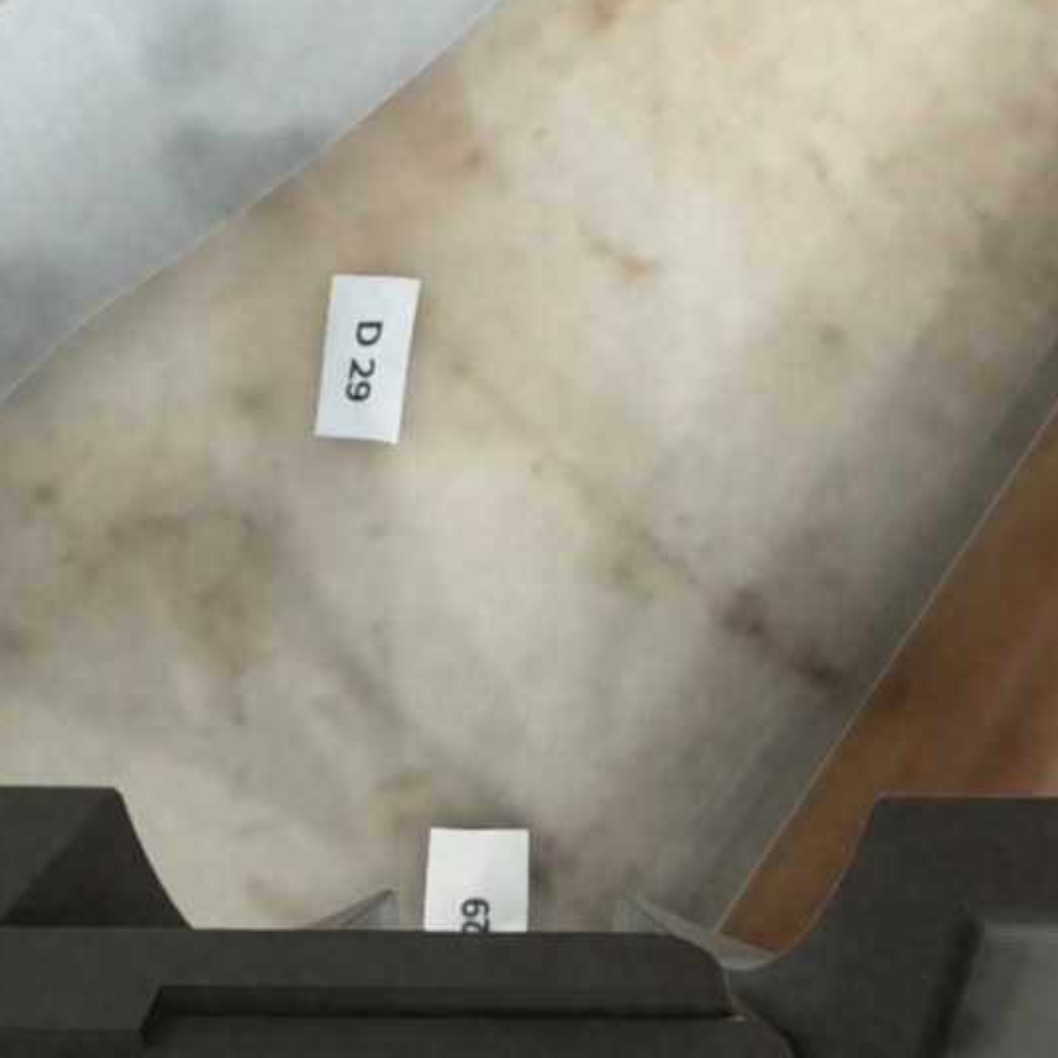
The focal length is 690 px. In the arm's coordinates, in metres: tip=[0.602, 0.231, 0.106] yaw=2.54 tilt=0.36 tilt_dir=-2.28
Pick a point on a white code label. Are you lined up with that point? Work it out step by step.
White code label: at (351, 366)
Where the gripper would land: (505, 885)
Offset right in the picture ≈ -0.036 m
Offset up in the picture ≈ 0.114 m
Picture right, in the arm's axes = (cos(yaw), sin(yaw)) = (cos(2.54), sin(2.54)) = (-0.824, 0.566)
Picture up, in the arm's axes = (-sin(yaw), cos(yaw)) = (-0.566, -0.824)
Move = offset right × picture right + offset up × picture up = -0.036 × (-0.824, 0.566) + 0.114 × (-0.566, -0.824) = (-0.035, -0.114) m
New position = tip + move = (0.602, 0.231) + (-0.035, -0.114) = (0.567, 0.117) m
Length of the move = √((-0.035)² + (-0.114)²) = 0.119 m
Lined up (within 0.02 m)? 0.119 ≥ 0.02, so no
